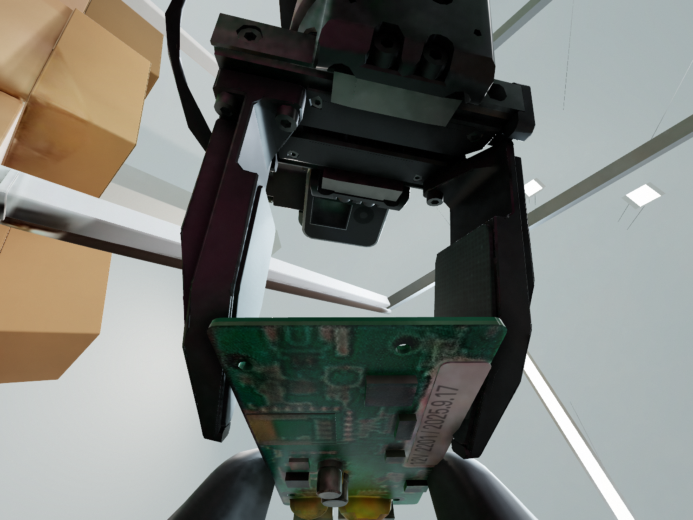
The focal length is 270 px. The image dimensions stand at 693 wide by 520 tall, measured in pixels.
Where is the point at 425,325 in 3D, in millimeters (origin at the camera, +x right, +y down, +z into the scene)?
(12, 10, 41)

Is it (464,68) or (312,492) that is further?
(312,492)

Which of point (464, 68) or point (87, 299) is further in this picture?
point (87, 299)

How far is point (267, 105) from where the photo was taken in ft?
0.208

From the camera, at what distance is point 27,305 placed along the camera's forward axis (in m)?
0.990

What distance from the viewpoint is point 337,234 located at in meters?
0.141

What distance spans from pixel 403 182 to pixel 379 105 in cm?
3.7

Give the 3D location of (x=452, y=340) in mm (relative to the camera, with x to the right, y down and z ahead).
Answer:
(17, 13, 43)

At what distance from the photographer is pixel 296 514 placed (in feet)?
0.286

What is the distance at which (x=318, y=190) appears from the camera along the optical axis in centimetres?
10.0

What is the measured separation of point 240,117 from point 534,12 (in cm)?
152.5

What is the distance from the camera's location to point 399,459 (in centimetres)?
6.7

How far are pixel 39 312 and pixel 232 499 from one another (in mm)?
1491

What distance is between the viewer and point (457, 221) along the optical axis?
0.088m

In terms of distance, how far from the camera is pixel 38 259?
109.1 cm

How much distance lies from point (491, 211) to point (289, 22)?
98 millimetres

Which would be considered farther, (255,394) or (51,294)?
(51,294)
